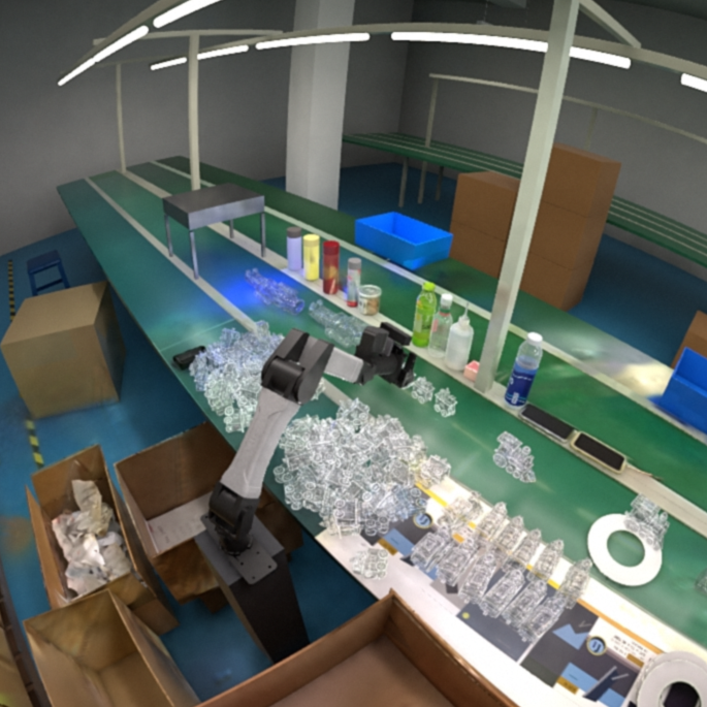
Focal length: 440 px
Q: Camera distance of the carton seen at (102, 696)? Use a full sentence.
A: Relative to the camera, the carton seen at (102, 696) sits at a depth of 98.0 centimeters.
Q: which of the spot at (277, 689) and the phone seen at (615, 458) does the camera see from farther away
Use a full sentence.
A: Of the pair the spot at (277, 689) and the phone seen at (615, 458), the one farther out is the phone seen at (615, 458).
Q: When you look at this photo, can you tell me which of the two, the crumpled packing sheet seen at (78, 549) or the spot at (309, 220), is positioned farther away from the camera that took it? Use a full sentence.
A: Out of the crumpled packing sheet seen at (78, 549) and the spot at (309, 220), the one further from the camera is the spot at (309, 220).
Q: What's the range from the camera to the spot at (510, 636)? Use a full sentence.
A: The range from the camera to the spot at (510, 636) is 65.6 centimeters.
